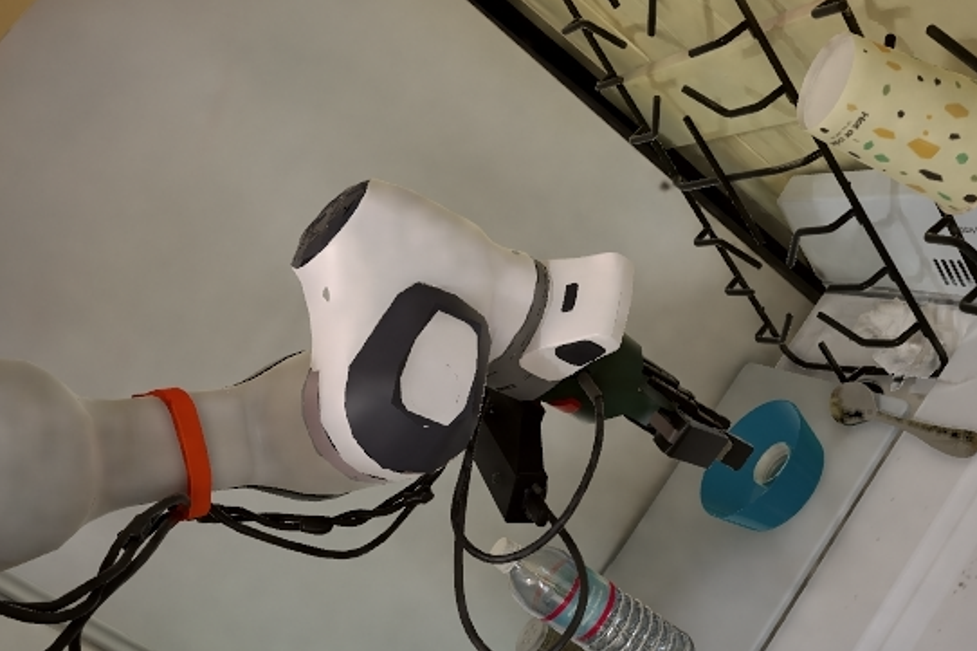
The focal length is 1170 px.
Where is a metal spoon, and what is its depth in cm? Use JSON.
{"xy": [849, 404], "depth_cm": 102.0}
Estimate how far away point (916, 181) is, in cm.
68.0
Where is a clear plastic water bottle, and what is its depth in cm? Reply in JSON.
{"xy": [640, 637], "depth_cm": 93.5}
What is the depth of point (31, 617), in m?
0.521
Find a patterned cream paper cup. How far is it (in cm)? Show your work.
Pixel: (884, 96)
Edges: (890, 176), (929, 63)
Apparent size = sqrt((929 - 890)^2 + (176 - 63)^2) = 120 px
True size ≈ 6.7 cm
Distance from the camera = focal length * true size / apparent size = 1170 * 6.7 / 120 = 65.3 cm
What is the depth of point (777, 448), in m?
1.050
